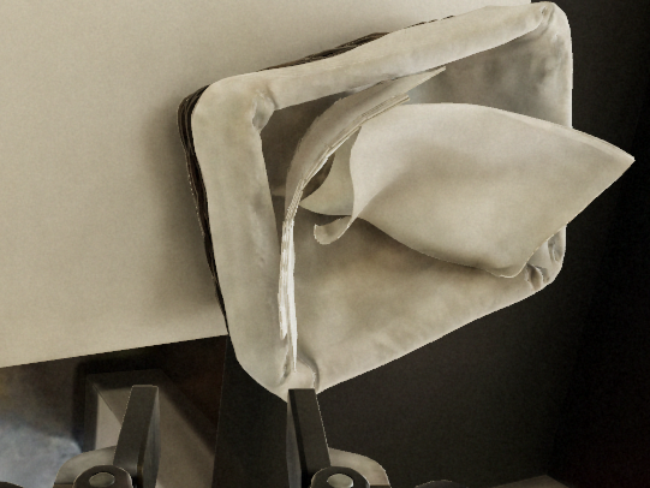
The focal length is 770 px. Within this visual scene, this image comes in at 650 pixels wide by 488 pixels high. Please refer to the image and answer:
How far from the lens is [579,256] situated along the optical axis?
3.215 ft

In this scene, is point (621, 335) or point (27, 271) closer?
point (27, 271)

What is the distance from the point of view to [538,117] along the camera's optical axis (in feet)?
1.296

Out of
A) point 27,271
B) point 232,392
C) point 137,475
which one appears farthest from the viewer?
point 232,392

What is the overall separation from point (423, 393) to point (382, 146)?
604mm

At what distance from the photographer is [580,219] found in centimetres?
96.0

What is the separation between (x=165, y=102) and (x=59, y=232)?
8.0cm

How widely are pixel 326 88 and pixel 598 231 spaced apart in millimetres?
758

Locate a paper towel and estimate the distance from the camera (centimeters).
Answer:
(470, 156), 36.2 centimeters

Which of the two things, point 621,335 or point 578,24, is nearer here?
point 578,24

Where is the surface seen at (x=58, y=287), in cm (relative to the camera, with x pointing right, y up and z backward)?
(-12.9, -2.1, -35.8)

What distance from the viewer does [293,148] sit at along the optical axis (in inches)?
15.72

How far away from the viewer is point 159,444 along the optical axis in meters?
0.194

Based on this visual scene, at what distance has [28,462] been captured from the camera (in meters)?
1.148

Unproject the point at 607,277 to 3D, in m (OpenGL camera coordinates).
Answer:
(0.346, -0.042, -1.002)

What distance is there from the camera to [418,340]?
14.76 inches

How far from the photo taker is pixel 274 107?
0.967ft

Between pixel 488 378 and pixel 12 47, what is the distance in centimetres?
76.0
